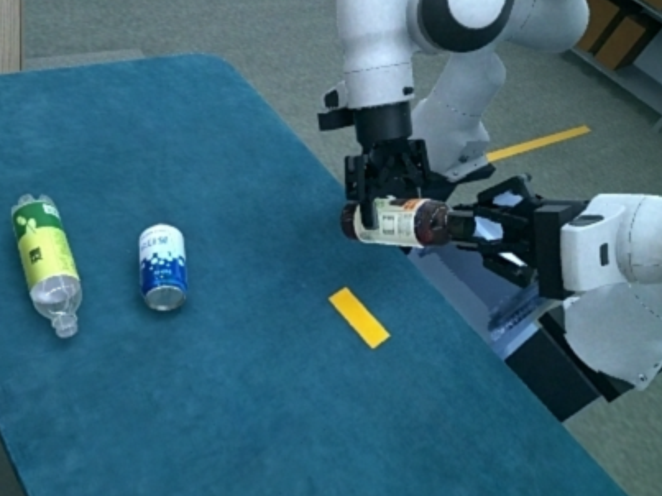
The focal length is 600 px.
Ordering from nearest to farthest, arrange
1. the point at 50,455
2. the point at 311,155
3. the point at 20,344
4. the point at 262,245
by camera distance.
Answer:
the point at 50,455 → the point at 20,344 → the point at 262,245 → the point at 311,155

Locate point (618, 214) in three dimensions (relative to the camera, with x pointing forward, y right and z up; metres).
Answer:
(0.609, 0.269, 0.032)

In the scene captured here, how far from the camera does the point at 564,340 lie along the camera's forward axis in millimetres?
1095

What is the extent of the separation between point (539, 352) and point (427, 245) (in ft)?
1.452

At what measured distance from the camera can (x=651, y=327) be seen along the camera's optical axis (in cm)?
99.4

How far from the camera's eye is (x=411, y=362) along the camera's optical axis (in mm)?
948

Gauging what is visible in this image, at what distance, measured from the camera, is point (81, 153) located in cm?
97.1

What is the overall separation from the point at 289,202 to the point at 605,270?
0.589 m

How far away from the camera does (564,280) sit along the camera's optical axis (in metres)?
0.612

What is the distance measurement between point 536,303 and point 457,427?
0.452m

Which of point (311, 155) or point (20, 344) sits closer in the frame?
point (20, 344)

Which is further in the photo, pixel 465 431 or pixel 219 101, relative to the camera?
pixel 219 101

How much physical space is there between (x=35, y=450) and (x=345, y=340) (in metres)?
0.457

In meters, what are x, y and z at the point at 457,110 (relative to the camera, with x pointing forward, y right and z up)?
(1.192, 0.238, 0.264)

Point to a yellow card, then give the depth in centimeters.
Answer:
[352, 304], 97.7 centimeters

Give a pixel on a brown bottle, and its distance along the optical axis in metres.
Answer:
(413, 220), 0.798 metres

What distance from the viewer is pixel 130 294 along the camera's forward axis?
82.9cm

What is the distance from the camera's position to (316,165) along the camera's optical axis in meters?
1.189

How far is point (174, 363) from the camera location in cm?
78.7
